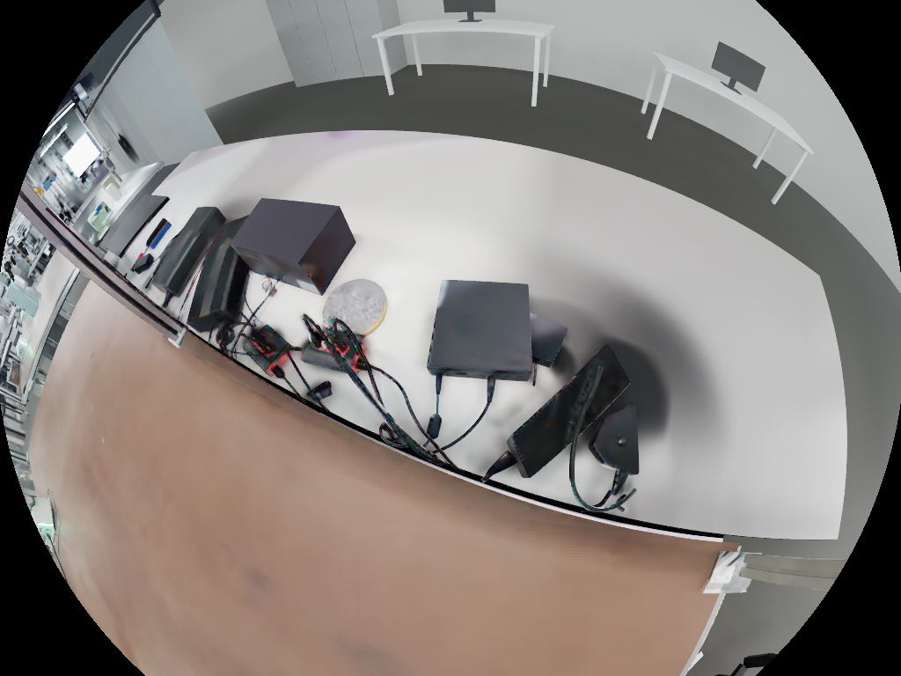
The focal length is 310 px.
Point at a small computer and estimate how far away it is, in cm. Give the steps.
Pixel: (477, 341)
Endpoints: (433, 327), (530, 333)
Size in the image = √((530 − 433)² + (333 − 327)²) = 97 px
Physical size ≈ 13.5 cm
Distance = focal length × physical size ÷ size in the image = 310 × 13.5 ÷ 97 = 43.1 cm
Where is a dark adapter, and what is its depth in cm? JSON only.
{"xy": [614, 434], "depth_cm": 36.3}
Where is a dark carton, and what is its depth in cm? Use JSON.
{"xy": [309, 237], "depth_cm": 46.1}
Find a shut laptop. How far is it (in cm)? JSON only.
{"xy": [132, 223], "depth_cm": 83.7}
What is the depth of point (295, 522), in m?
0.37
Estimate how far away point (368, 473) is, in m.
0.40
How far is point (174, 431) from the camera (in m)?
0.44
